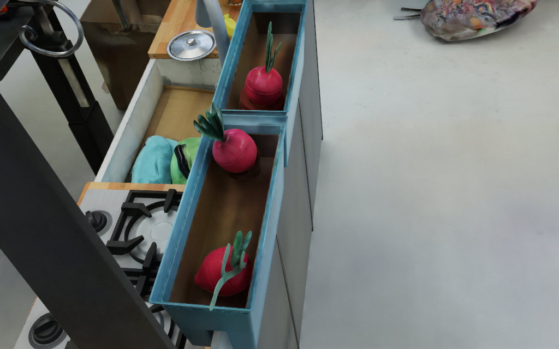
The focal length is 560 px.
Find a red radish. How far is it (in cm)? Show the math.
Location: (243, 156)
Endpoints: (212, 153), (237, 129)
Size in the image = sqrt((237 - 212)**2 + (153 - 129)**2) = 35 px
Physical size ~ 4.1 cm
Distance = focal length * physical size / size in the image = 560 * 4.1 / 35 = 65.6 cm
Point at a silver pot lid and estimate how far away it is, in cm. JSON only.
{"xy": [197, 45], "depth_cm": 106.3}
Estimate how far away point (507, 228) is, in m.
1.40
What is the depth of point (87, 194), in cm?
82.4
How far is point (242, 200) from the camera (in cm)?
66.7
